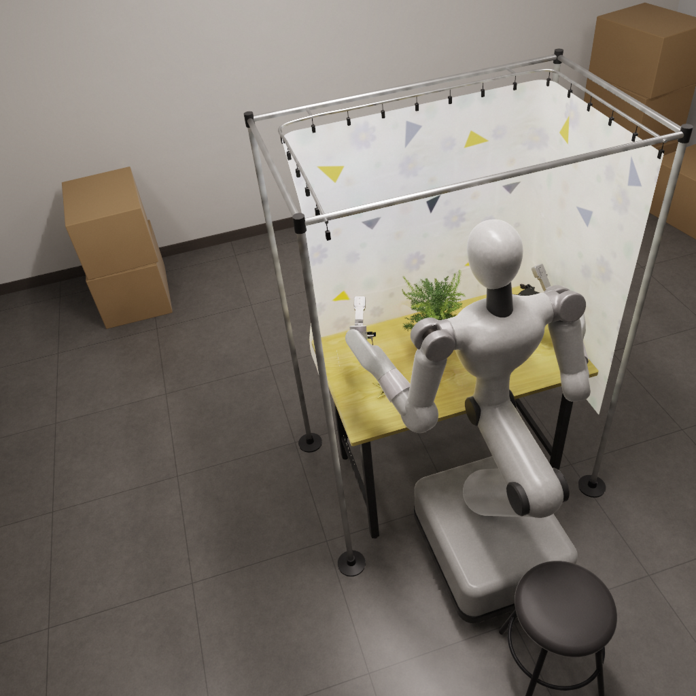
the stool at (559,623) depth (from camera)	2.2m
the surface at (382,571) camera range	2.9m
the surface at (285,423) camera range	3.5m
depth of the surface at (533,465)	2.1m
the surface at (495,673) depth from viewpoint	2.5m
